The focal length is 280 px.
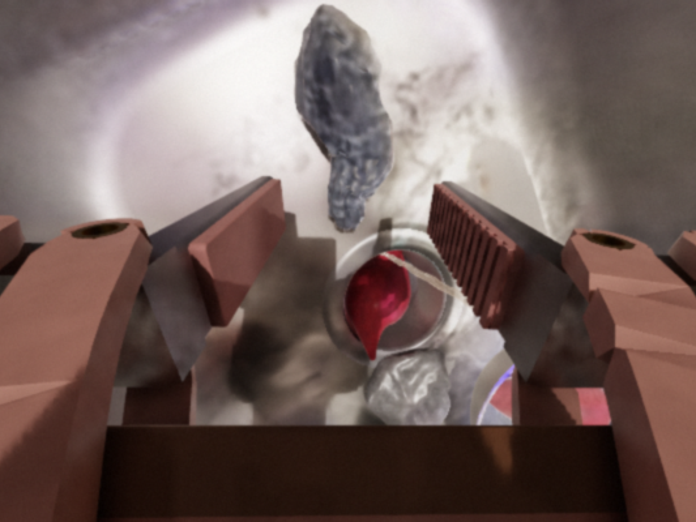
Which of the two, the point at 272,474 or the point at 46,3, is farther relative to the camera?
the point at 46,3

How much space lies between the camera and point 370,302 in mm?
197

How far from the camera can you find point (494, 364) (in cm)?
19.0

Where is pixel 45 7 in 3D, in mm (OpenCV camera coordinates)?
(-120, -101, 117)

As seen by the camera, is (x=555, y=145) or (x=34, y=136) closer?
(x=34, y=136)

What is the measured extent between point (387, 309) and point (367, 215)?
69mm

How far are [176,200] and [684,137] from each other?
0.867 ft

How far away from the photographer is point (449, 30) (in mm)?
162

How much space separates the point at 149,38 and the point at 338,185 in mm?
113

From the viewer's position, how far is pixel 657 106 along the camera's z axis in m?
0.13

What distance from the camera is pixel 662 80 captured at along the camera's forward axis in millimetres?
121

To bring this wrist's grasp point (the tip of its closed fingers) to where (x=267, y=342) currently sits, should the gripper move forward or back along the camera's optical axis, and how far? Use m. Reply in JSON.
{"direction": "forward", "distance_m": 0.085}

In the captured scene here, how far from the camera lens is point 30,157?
136mm

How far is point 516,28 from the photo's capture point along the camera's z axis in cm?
15.7

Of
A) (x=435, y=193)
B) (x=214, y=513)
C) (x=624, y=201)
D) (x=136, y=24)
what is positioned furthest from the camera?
(x=624, y=201)

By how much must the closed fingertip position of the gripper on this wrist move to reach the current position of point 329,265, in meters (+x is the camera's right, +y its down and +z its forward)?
(-0.016, 0.025, 0.083)

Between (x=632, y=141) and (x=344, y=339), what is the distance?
21.1cm

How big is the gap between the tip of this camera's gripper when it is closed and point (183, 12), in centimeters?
13.1

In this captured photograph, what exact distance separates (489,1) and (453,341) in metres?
0.23

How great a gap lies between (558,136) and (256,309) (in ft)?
0.75

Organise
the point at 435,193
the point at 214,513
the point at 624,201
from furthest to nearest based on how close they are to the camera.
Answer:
the point at 624,201
the point at 435,193
the point at 214,513

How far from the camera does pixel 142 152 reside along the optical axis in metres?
0.15

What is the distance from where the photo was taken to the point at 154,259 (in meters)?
0.04

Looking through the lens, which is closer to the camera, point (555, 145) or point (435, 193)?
point (435, 193)

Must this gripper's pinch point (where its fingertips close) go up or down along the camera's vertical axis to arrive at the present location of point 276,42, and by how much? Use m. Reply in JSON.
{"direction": "up", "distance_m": 0.096}

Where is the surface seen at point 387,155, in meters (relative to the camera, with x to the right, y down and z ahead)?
(0.023, -0.059, 0.153)

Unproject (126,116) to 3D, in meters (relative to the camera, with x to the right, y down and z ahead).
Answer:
(-0.114, -0.075, 0.149)
